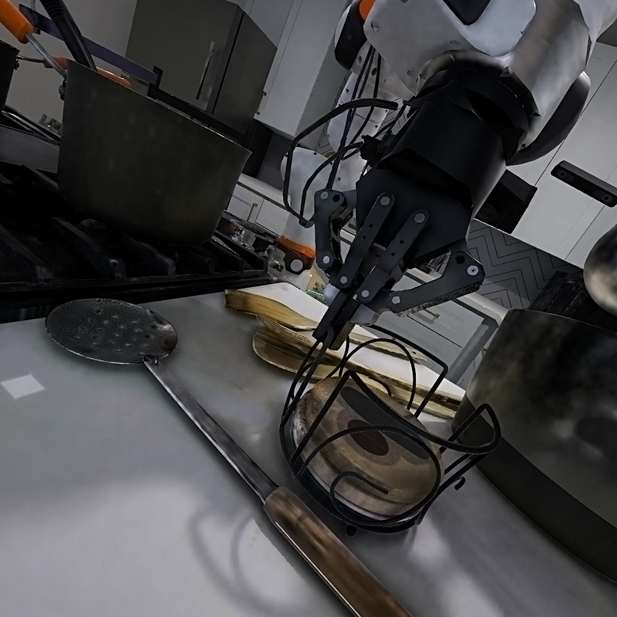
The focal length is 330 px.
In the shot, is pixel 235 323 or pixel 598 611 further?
pixel 235 323

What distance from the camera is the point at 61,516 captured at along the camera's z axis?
13.8cm

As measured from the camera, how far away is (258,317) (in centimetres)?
33.9

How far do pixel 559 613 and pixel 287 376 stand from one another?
238 mm

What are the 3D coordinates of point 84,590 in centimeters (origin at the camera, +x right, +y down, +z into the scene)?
(-8.1, 10.2, 12.1)

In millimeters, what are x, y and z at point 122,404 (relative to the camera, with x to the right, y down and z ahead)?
(-110, 57, 201)

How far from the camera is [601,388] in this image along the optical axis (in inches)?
9.13

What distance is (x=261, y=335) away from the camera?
33.4 cm

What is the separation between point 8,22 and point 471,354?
1869mm

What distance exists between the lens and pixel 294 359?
324mm

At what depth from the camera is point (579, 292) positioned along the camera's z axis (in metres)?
1.481

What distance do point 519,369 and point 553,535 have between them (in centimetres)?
12.9

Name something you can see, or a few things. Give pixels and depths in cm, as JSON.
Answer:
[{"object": "black pot", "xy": [141, 167], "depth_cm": 31.9}, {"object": "wire holder", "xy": [486, 448], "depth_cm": 16.3}, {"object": "metal skimmer", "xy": [301, 535], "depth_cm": 16.3}, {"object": "black utensil", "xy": [85, 57], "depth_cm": 34.6}, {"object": "wooden spatula", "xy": [251, 306], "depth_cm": 39.3}, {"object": "cast iron grate", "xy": [8, 242], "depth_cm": 24.6}]

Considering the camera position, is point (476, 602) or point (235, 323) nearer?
point (476, 602)

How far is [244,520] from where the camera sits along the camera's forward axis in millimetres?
168

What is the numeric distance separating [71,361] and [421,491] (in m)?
0.225

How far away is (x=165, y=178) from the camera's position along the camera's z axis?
0.330 metres

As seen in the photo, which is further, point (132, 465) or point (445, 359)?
point (445, 359)
